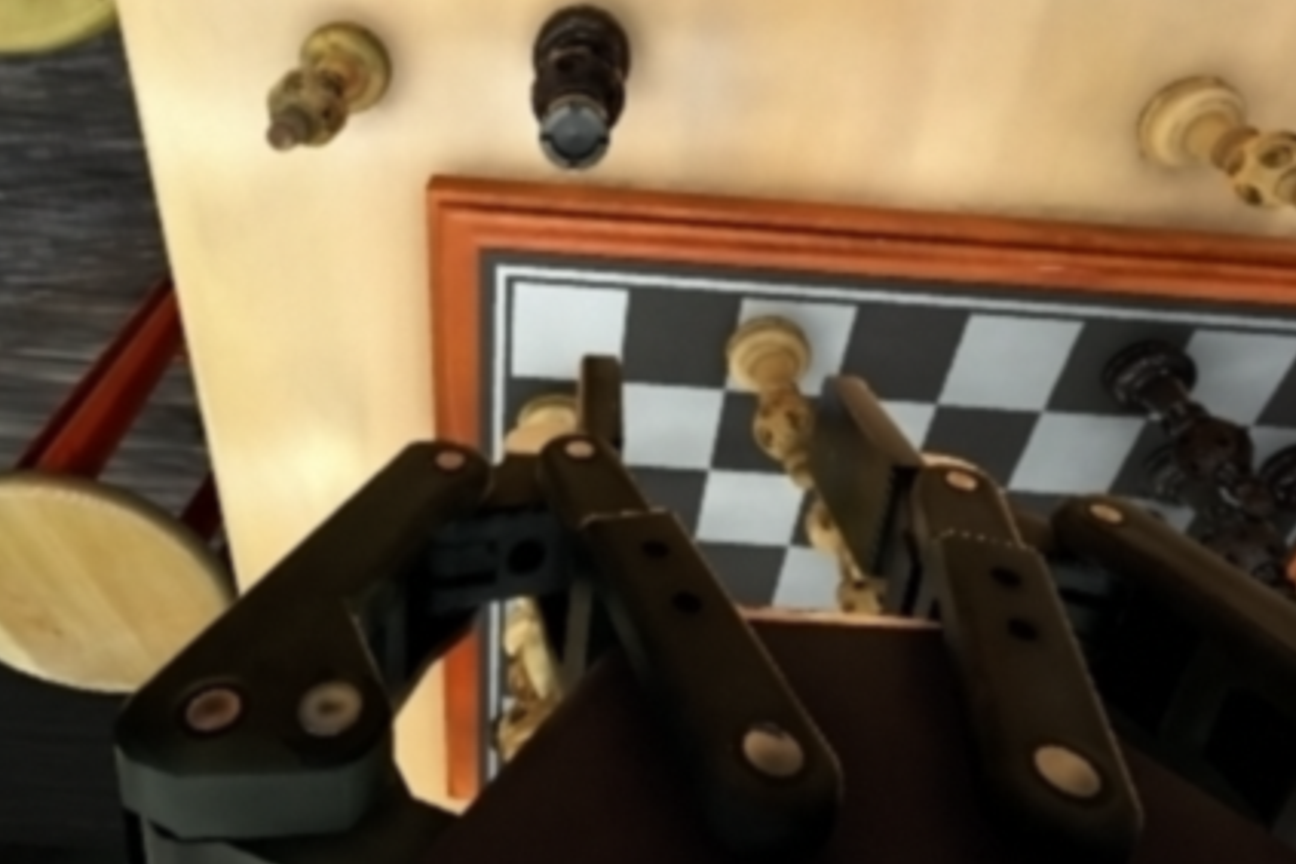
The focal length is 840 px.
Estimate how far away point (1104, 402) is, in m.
0.31
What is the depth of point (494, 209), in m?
0.28
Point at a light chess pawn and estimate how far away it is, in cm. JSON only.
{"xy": [1263, 176], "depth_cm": 22.8}
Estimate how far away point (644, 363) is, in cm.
30.3
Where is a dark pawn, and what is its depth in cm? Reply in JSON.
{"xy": [1208, 461], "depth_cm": 25.5}
